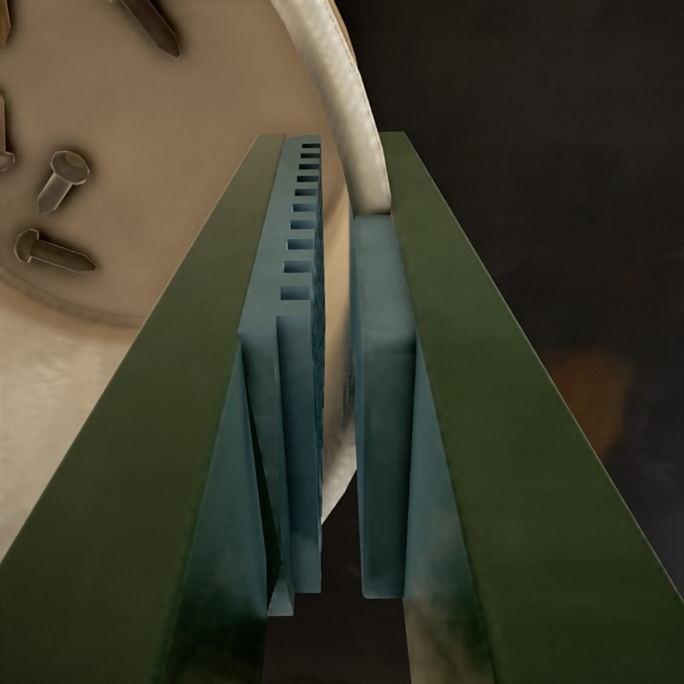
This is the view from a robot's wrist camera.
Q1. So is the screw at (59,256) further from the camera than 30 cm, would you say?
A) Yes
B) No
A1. B) No

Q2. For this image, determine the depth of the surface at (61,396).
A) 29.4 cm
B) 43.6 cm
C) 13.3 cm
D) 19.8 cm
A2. C) 13.3 cm

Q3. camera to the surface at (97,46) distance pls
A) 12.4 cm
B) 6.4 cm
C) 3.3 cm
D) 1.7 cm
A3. A) 12.4 cm

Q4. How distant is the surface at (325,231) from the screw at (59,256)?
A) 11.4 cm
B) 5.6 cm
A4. B) 5.6 cm

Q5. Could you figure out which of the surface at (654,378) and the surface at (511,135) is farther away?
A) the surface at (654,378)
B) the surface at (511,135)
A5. A) the surface at (654,378)

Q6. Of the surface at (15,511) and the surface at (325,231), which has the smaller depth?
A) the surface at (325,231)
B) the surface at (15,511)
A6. B) the surface at (15,511)

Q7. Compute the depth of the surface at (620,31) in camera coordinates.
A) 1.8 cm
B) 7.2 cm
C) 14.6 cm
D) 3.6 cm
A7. C) 14.6 cm

